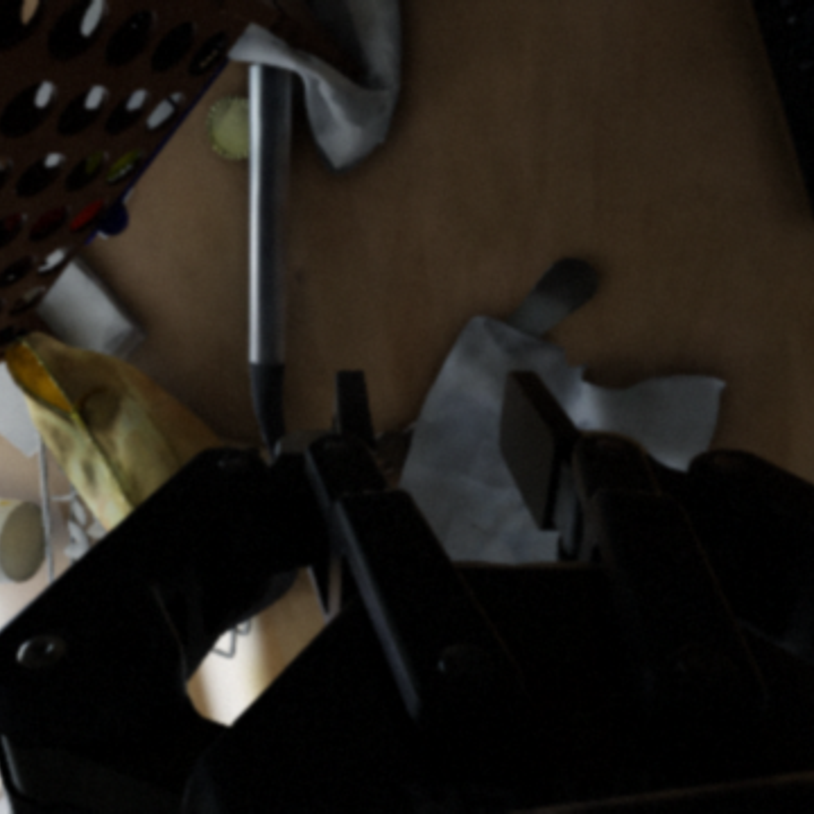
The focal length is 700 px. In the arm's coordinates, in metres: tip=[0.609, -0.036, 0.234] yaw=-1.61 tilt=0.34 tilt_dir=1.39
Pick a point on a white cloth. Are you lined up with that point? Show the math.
White cloth: pixel (351, 111)
Spot straight below the gripper: (509, 253)
Offset right in the image ≈ -0.082 m
Offset up in the image ≈ 0.068 m
Image right, in the arm's axes = (cos(yaw), sin(yaw)) = (cos(-1.61), sin(-1.61)) = (-0.039, -0.999)
Image up, in the arm's axes = (-sin(yaw), cos(yaw)) = (0.999, -0.039)
Move = offset right * image right + offset up * image up = -0.082 * (-0.039, -0.999) + 0.068 * (0.999, -0.039) = (0.071, 0.079) m
Goal = tip + move = (0.609, -0.036) + (0.071, 0.079) = (0.680, 0.043) m
Distance to move = sqrt(0.071^2 + 0.079^2) = 0.106 m
Lined up (within 0.02 m)? 0.106 >= 0.02, so no
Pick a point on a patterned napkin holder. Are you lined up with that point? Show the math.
Patterned napkin holder: pixel (75, 548)
Spot straight below the gripper: (509, 253)
Offset right in the image ≈ -0.278 m
Offset up in the image ≈ -0.222 m
Image right, in the arm's axes = (cos(yaw), sin(yaw)) = (cos(-1.61), sin(-1.61)) = (-0.039, -0.999)
Image up, in the arm's axes = (-sin(yaw), cos(yaw)) = (0.999, -0.039)
Move = offset right * image right + offset up * image up = -0.278 * (-0.039, -0.999) + (-0.222) * (0.999, -0.039) = (-0.211, 0.286) m
Goal = tip + move = (0.609, -0.036) + (-0.211, 0.286) = (0.398, 0.250) m
Distance to move = sqrt((-0.211)^2 + 0.286^2) = 0.355 m
Lined up (within 0.02 m)? 0.355 >= 0.02, so no
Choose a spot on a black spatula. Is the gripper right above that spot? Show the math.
Black spatula: pixel (272, 120)
Spot straight below the gripper: (509, 253)
Offset right in the image ≈ -0.124 m
Offset up in the image ≈ 0.064 m
Image right, in the arm's axes = (cos(yaw), sin(yaw)) = (cos(-1.61), sin(-1.61)) = (-0.039, -0.999)
Image up, in the arm's axes = (-sin(yaw), cos(yaw)) = (0.999, -0.039)
Move = offset right * image right + offset up * image up = -0.124 * (-0.039, -0.999) + 0.064 * (0.999, -0.039) = (0.069, 0.121) m
Goal = tip + move = (0.609, -0.036) + (0.069, 0.121) = (0.678, 0.085) m
Distance to move = sqrt(0.069^2 + 0.121^2) = 0.139 m
Lined up (within 0.02 m)? 0.139 >= 0.02, so no
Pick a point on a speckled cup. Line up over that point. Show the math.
Speckled cup: pixel (1, 537)
Spot straight below the gripper: (509, 253)
Offset right in the image ≈ -0.336 m
Offset up in the image ≈ -0.220 m
Image right, in the arm's axes = (cos(yaw), sin(yaw)) = (cos(-1.61), sin(-1.61)) = (-0.039, -0.999)
Image up, in the arm's axes = (-sin(yaw), cos(yaw)) = (0.999, -0.039)
Move = offset right * image right + offset up * image up = -0.336 * (-0.039, -0.999) + (-0.220) * (0.999, -0.039) = (-0.207, 0.344) m
Goal = tip + move = (0.609, -0.036) + (-0.207, 0.344) = (0.402, 0.308) m
Distance to move = sqrt((-0.207)^2 + 0.344^2) = 0.401 m
Lined up to begin with (within 0.02 m)? 0.401 >= 0.02, so no
